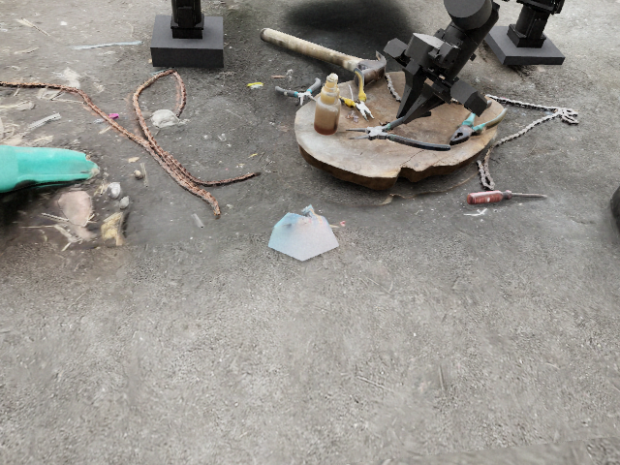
* **depth at the rusty chain at [6, 85]:** 38.7 in.
* **which farther the silver bicycle chain at [564, 113] vs the dark grey handled pliers at [371, 135]:** The silver bicycle chain.
* **the plastic scrap at [293, 230] distance to camera:** 30.6 in.
* **direct distance the dark grey handled pliers at [371, 135]–the plastic scrap at [293, 230]:** 7.6 in.
* **dist the brownish bottle at [331, 108] to the silver bicycle chain at [564, 113]:** 20.5 in.
* **line length the rusty chain at [6, 85] to the spot at pixel [61, 33]:** 7.6 in.
* **nearer of the spot at pixel [477, 181] and the spot at pixel [41, 250]:** The spot at pixel [41, 250].
* **camera-nearest of the brownish bottle at [331, 108] and the spot at pixel [340, 450]:** The spot at pixel [340, 450].
